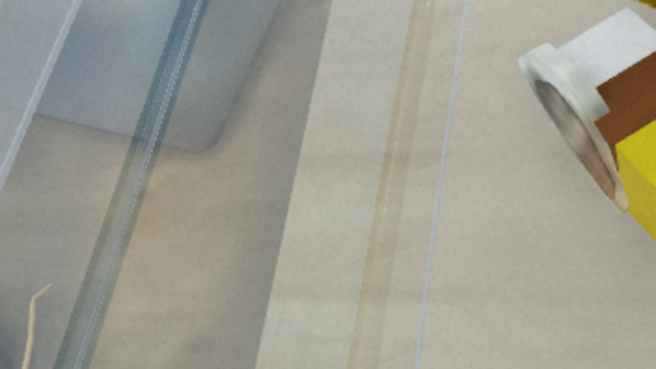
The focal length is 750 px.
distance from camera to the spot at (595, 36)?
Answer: 21.0 centimeters.
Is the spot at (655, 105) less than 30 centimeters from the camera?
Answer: Yes.
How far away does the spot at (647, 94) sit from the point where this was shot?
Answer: 19.2 centimeters.
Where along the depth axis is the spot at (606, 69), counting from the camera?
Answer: 20.2 centimeters.
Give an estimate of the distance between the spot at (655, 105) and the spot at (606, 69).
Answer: 1.9 centimeters.
